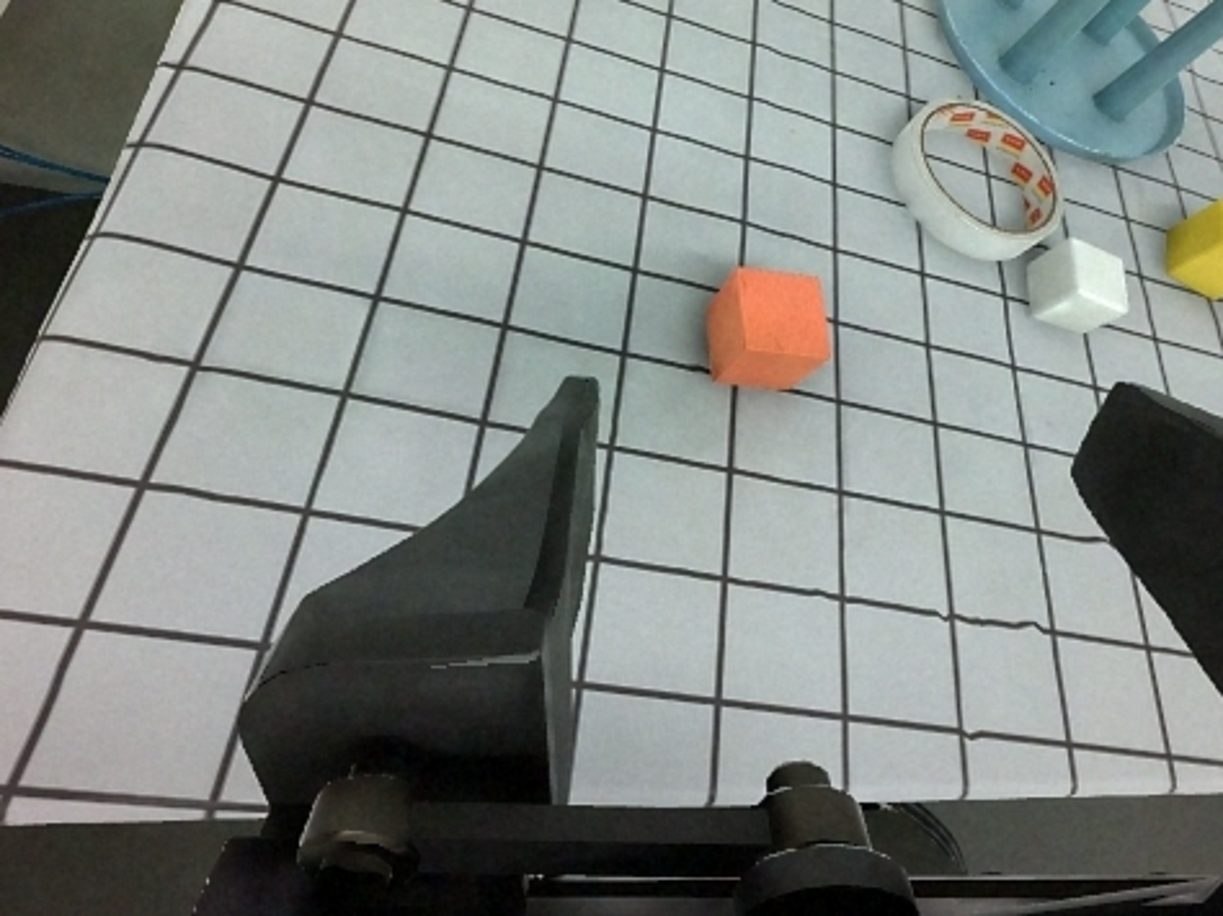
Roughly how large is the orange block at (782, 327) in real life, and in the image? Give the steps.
Actual span ≈ 4.7 cm
Opposite edges: (707, 327), (827, 327)
Apparent span = 827 − 707 = 120 px
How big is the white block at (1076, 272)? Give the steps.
Actual span ≈ 4.7 cm
Opposite edges: (1073, 237), (1081, 332)
Apparent span = √((1081 − 1073)² + (332 − 237)²) = 95 px
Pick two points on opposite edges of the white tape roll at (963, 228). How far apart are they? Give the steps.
Actual span ≈ 8.8 cm
Opposite edges: (913, 116), (1039, 242)
Apparent span = √((1039 − 913)² + (242 − 116)²) = 178 px
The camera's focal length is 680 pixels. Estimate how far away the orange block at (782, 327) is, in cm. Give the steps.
Distance from the camera = focal length × actual span ÷ apparent span = 680 × 4.7 ÷ 120 = 26.6 cm
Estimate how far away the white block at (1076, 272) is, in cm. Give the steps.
Distance from the camera = focal length × actual span ÷ apparent span = 680 × 4.7 ÷ 95 = 33.6 cm
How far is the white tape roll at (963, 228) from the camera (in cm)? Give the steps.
Distance from the camera = focal length × actual span ÷ apparent span = 680 × 8.8 ÷ 178 = 33.6 cm
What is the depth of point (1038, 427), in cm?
31.1
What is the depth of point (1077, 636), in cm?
27.3
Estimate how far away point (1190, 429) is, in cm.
10.2
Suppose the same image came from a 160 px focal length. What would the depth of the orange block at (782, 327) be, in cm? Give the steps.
Distance from the camera = focal length × actual span ÷ apparent span = 160 × 4.7 ÷ 120 = 6.3 cm
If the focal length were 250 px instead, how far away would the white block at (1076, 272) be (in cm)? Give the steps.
Distance from the camera = focal length × actual span ÷ apparent span = 250 × 4.7 ÷ 95 = 12.4 cm
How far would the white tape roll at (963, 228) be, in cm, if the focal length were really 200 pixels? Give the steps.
Distance from the camera = focal length × actual span ÷ apparent span = 200 × 8.8 ÷ 178 = 9.9 cm
